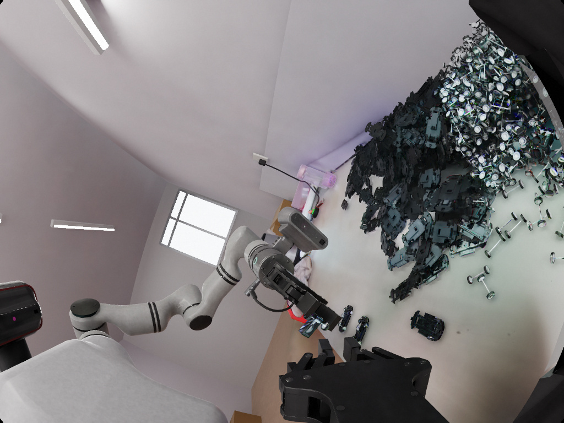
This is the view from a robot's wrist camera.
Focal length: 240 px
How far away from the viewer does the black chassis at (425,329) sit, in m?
0.252

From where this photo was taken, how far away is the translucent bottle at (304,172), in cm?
111.6

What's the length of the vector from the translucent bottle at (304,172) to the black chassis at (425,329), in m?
0.931

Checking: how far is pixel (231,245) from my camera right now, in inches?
19.5

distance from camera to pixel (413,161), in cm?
36.3

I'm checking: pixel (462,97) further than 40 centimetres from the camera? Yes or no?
No.

